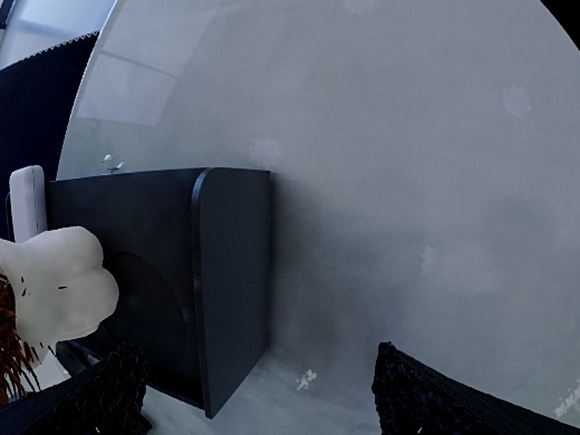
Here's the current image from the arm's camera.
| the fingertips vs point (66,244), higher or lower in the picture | lower |
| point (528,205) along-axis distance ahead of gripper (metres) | 0.06 |
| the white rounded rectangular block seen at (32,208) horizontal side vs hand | left |
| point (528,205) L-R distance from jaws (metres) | right 0.17 |
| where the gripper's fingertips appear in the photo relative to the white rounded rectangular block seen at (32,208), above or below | below |
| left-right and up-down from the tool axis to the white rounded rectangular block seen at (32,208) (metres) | left 0.18, then up 0.03 |
